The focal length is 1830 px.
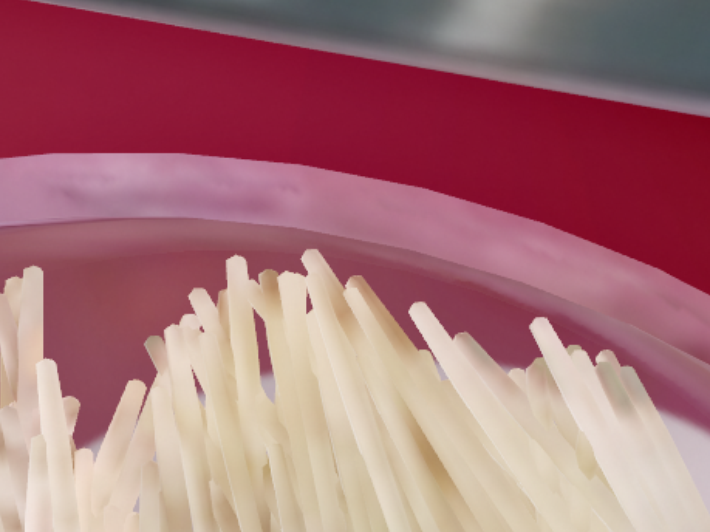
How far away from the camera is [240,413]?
0.459ft

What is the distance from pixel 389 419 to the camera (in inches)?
5.44

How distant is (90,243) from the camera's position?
136 millimetres

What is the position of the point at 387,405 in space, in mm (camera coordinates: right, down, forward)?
(2, 11, 138)

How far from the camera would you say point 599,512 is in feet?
0.457

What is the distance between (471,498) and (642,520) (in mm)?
13

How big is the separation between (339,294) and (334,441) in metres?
0.012

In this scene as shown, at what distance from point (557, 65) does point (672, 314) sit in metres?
0.025

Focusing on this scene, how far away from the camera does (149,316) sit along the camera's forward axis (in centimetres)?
14.4

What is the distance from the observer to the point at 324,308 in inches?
5.35

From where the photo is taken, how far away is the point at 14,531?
0.465 feet

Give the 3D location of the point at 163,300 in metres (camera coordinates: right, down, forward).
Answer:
(-0.015, 0.003, 0.144)

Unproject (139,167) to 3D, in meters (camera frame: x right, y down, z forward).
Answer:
(-0.012, -0.006, 0.108)

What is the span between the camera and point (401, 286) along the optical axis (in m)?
0.141

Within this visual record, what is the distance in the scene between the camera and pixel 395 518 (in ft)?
0.462
